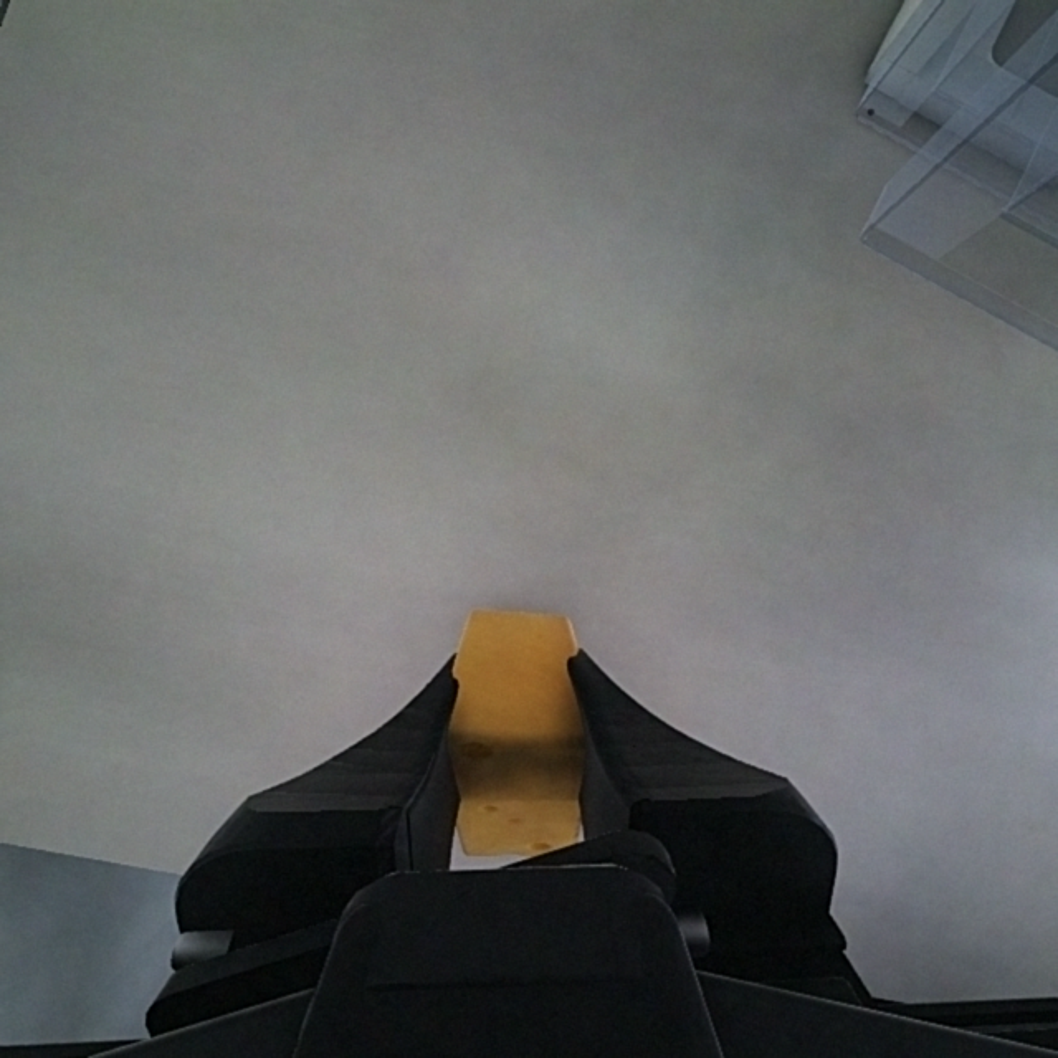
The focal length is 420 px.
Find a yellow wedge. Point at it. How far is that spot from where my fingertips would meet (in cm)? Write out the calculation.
Where the fingertips would meet: pixel (518, 681), depth: about 11.9 cm
Yellow wedge: pixel (521, 657), depth: about 10.7 cm
Ahead = object depth - fingertip depth = 10.7 - 11.9 = -1.2 cm
Right of the fingertips: about 0.1 cm
Down from the fingertips: about -1.0 cm
Distance = sqrt(ahead^2 + right^2 + down^2) = sqrt((-1.2)^2 + 0.1^2 + (-1.0)^2) = 1.6 cm
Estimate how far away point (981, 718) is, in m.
0.179
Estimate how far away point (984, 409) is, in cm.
18.8
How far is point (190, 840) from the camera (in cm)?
16.4
